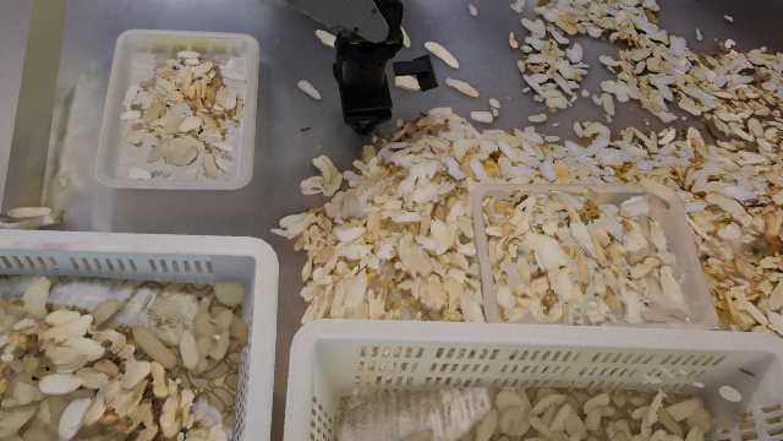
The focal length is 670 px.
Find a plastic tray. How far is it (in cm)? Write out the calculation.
Pixel: (136, 44)
Edges: (105, 106), (255, 114)
Size in pixels = sqrt((255 - 105)**2 + (114 - 106)**2) = 150 px
Real size ~ 20.8 cm
Depth = focal length * real size / size in pixels = 670 * 20.8 / 150 = 92.9 cm
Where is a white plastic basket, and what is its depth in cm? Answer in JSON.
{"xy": [244, 252], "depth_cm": 70.2}
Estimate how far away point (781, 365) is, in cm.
71.9
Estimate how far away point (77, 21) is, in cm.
103.9
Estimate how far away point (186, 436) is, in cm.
68.4
